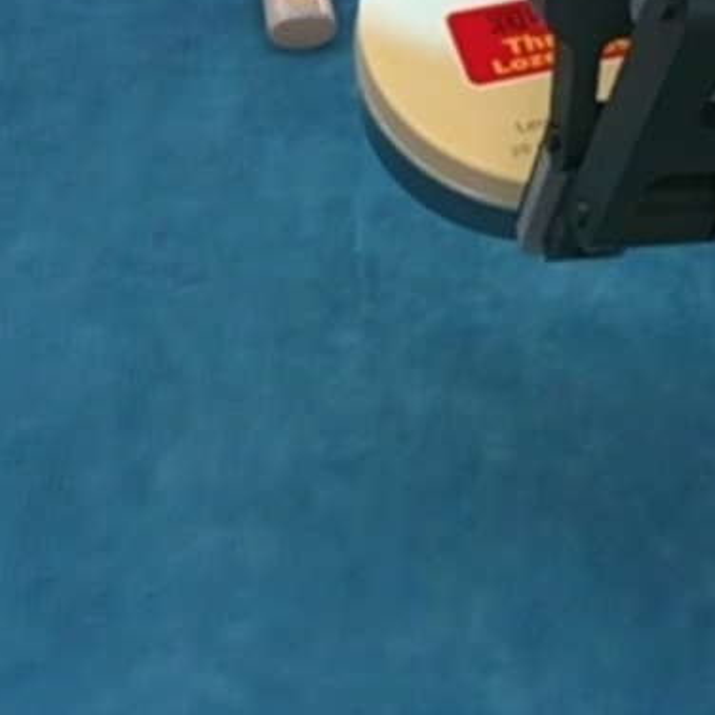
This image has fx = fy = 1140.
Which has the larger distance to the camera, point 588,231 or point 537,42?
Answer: point 537,42
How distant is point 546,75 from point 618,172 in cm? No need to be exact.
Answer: 8
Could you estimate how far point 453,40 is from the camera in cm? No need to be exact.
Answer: 23
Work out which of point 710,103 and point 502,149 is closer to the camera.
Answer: point 710,103
